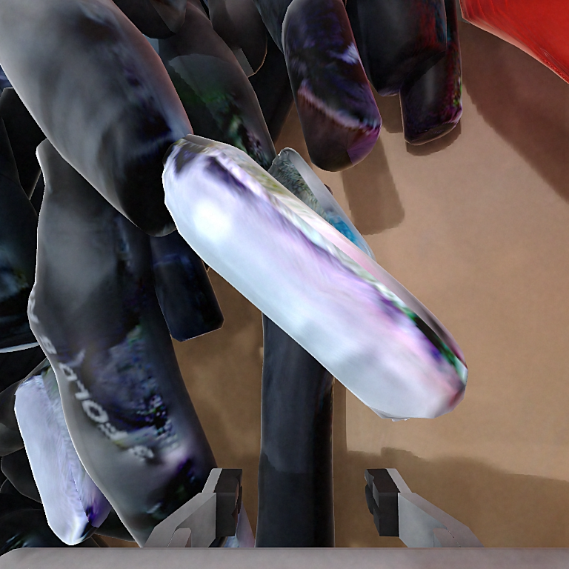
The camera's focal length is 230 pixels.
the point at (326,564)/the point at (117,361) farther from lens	point at (117,361)
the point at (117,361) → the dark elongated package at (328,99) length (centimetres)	14
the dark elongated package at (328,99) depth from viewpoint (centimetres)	9
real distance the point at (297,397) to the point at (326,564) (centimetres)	6
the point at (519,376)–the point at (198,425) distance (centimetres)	18
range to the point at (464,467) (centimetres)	13
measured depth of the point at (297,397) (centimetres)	13
